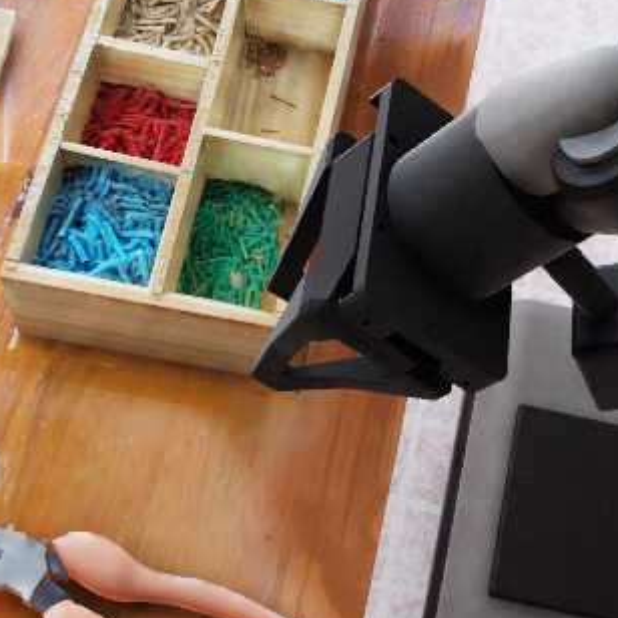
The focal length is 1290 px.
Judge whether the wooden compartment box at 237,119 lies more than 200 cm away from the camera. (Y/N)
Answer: N.
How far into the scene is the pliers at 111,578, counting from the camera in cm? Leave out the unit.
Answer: 58.1
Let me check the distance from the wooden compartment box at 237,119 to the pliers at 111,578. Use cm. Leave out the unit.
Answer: 26.7
